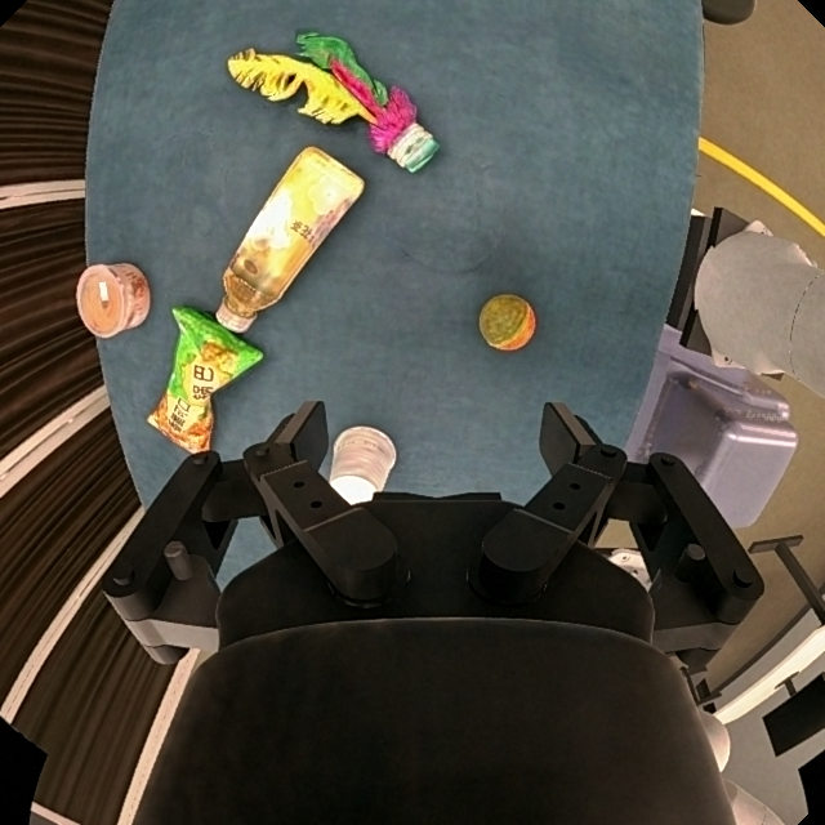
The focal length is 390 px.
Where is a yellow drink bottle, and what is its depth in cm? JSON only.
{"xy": [289, 244], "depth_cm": 30.0}
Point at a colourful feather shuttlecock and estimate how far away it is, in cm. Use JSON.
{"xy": [400, 128], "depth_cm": 27.4}
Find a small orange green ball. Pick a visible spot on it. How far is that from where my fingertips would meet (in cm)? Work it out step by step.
Where the fingertips would meet: pixel (434, 417), depth: about 15.6 cm
Small orange green ball: pixel (500, 329), depth: about 33.4 cm
Forward = object depth - fingertip depth = 33.4 - 15.6 = 17.8 cm
Right of the fingertips: about 7.0 cm
Down from the fingertips: about -7.6 cm
Total distance = sqrt(forward^2 + right^2 + down^2) = sqrt(17.8^2 + 7.0^2 + (-7.6)^2) = 20.6 cm
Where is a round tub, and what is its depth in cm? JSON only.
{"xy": [130, 282], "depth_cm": 34.5}
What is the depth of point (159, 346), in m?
0.41
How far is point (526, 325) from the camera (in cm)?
33.3
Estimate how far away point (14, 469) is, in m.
0.50
